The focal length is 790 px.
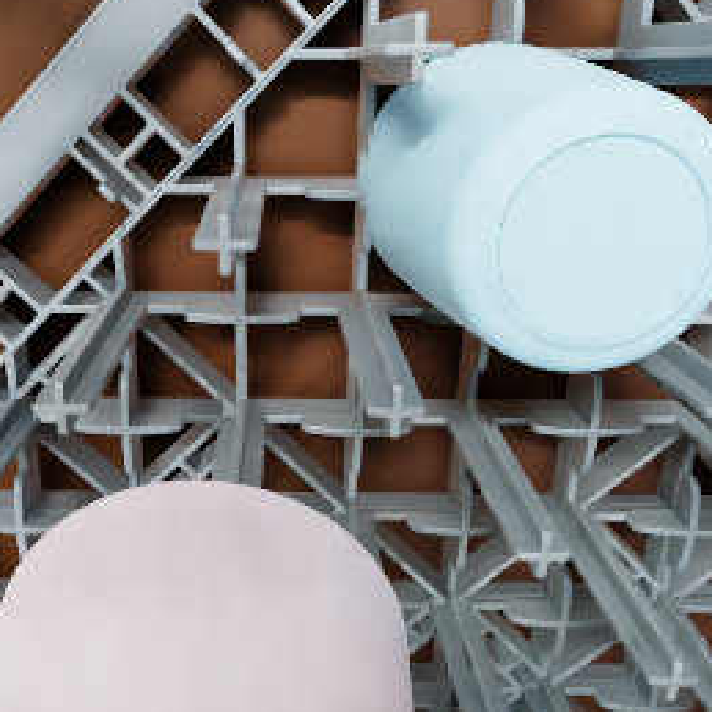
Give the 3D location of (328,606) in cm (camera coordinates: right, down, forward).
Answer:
(-0.4, 3.7, 11.7)

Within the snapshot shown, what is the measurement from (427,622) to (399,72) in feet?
0.68

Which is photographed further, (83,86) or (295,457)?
(295,457)

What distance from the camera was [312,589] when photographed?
4.61 inches

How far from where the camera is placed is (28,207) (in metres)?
0.24

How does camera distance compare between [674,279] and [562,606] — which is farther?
[562,606]

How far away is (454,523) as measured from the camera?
0.893 feet

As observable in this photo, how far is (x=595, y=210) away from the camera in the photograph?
15.5 cm

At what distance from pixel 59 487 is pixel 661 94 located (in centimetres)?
22.9

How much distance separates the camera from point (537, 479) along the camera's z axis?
0.30 m

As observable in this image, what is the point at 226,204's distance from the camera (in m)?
0.17

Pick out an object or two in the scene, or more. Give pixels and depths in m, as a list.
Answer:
- light blue cup [490,221]: 0.154 m

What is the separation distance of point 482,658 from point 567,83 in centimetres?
18.6

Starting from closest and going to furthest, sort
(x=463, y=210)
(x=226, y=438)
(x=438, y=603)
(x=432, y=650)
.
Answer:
(x=463, y=210), (x=226, y=438), (x=438, y=603), (x=432, y=650)

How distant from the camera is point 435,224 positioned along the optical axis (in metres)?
0.17

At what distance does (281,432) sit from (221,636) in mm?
173

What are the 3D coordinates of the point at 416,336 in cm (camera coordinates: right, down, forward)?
(1.9, -0.6, 27.4)

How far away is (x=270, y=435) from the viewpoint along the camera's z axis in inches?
10.39
